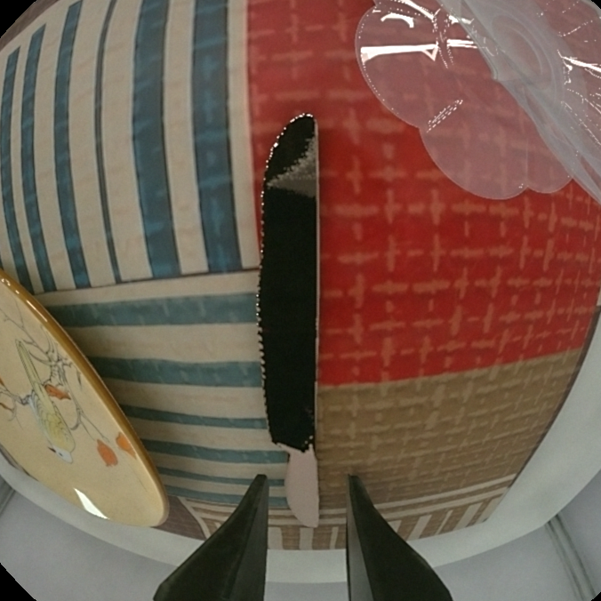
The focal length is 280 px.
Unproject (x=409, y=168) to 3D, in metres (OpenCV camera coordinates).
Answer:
(0.031, -0.038, 0.071)

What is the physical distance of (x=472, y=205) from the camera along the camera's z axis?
0.07 m

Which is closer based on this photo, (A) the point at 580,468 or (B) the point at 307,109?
(B) the point at 307,109

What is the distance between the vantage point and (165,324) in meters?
0.09

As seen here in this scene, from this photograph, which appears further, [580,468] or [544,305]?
[580,468]

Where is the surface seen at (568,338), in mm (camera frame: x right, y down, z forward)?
(127, 18, 90)

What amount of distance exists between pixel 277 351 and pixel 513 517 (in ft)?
1.21

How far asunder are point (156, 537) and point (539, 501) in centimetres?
44.5

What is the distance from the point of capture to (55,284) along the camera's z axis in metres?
0.09

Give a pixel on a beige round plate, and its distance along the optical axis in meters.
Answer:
(55,422), 0.111 meters

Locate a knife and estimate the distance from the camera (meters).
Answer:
(276,286), 0.081 meters

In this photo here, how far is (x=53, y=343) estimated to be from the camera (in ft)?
0.27

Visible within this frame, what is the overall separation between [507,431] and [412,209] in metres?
0.13

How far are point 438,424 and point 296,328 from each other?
83 millimetres

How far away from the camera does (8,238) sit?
8.0cm

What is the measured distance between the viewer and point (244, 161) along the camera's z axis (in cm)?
7.1

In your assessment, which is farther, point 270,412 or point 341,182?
point 270,412

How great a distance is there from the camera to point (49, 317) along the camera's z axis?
2.53 inches

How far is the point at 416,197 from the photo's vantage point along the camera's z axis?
2.90 inches
